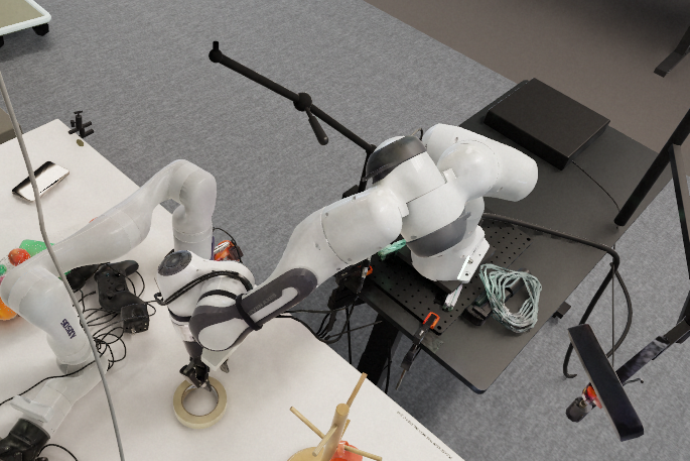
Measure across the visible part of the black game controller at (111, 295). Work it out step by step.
Physical size ≈ 7.9 cm
Edges: (100, 305), (126, 283)
Apparent size = √((126 − 100)² + (305 − 283)²) = 34 px
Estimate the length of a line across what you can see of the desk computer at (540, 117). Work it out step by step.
Physical size ≈ 30.6 cm
Edges: (505, 97), (588, 146)
Apparent size = √((588 − 505)² + (146 − 97)²) = 96 px
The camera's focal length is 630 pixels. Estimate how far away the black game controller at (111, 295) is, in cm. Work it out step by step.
Distance = focal length × physical size / apparent size = 630 × 7.9 / 34 = 146.4 cm
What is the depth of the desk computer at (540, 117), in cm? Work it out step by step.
Distance = focal length × physical size / apparent size = 630 × 30.6 / 96 = 200.8 cm
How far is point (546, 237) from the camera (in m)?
1.773
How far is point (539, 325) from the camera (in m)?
1.568
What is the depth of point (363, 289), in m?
1.579
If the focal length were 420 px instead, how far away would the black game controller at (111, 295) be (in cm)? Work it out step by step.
Distance = focal length × physical size / apparent size = 420 × 7.9 / 34 = 97.6 cm
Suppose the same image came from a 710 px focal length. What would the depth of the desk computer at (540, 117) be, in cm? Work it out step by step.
Distance = focal length × physical size / apparent size = 710 × 30.6 / 96 = 226.3 cm
